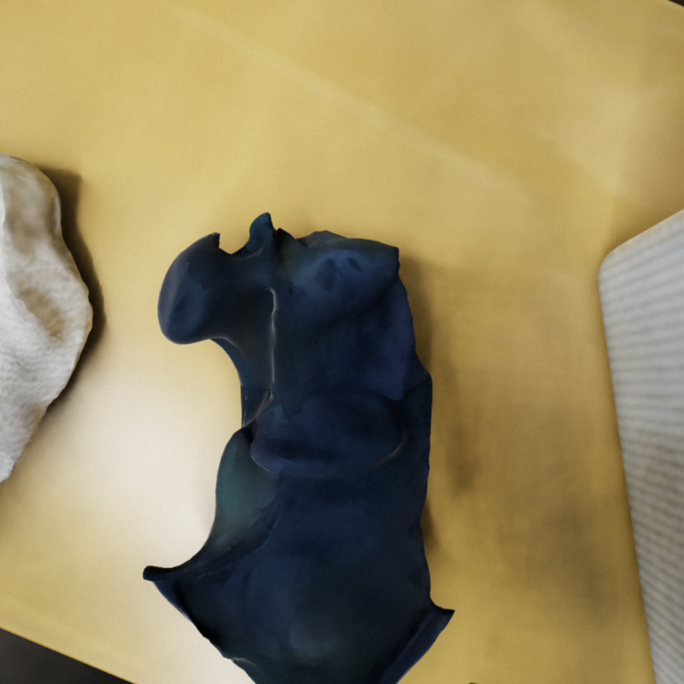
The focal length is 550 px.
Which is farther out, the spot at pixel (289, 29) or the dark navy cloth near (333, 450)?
The spot at pixel (289, 29).
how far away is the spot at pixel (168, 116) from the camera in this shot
0.301 metres.
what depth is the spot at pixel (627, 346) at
0.276 metres.
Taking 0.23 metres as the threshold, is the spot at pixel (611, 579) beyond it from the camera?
Yes.
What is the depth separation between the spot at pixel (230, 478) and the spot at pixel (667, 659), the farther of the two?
0.042 metres.
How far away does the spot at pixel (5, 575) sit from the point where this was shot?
0.282 metres.
